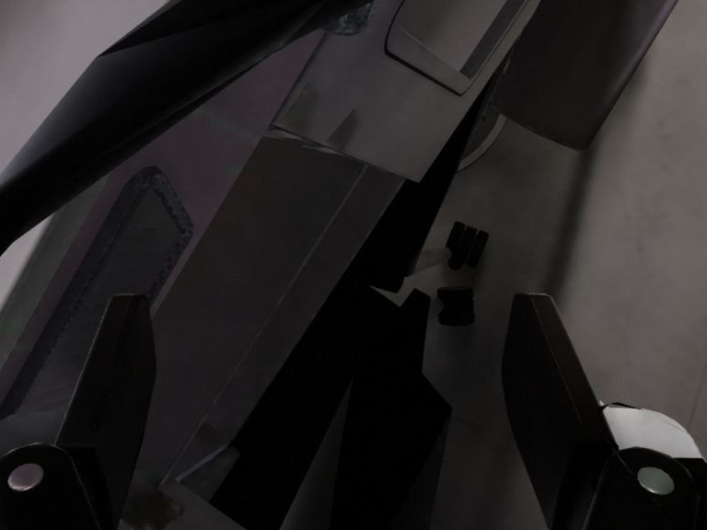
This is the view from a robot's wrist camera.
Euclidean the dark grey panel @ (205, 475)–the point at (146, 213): 355 mm
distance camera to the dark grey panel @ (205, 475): 500 mm
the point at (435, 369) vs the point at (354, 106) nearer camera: the point at (354, 106)
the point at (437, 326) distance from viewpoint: 1018 mm
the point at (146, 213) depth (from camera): 187 mm
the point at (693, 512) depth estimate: 94 mm
